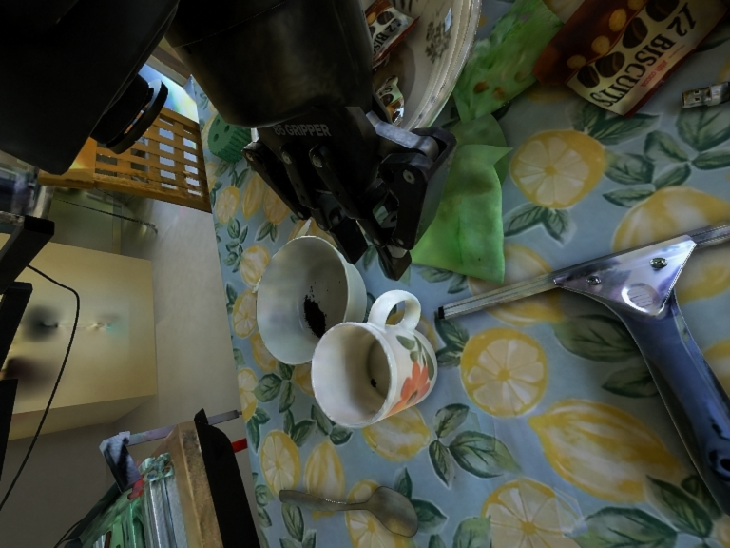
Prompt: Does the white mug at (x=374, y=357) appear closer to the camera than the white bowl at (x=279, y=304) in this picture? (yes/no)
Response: yes

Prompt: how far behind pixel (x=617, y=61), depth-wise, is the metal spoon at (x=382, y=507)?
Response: Roughly 63 millimeters farther from the camera.

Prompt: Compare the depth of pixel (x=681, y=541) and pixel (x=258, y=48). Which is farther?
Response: Pixel (x=681, y=541) is further.

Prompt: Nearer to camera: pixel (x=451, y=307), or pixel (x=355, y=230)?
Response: Pixel (x=355, y=230), by the look of it.

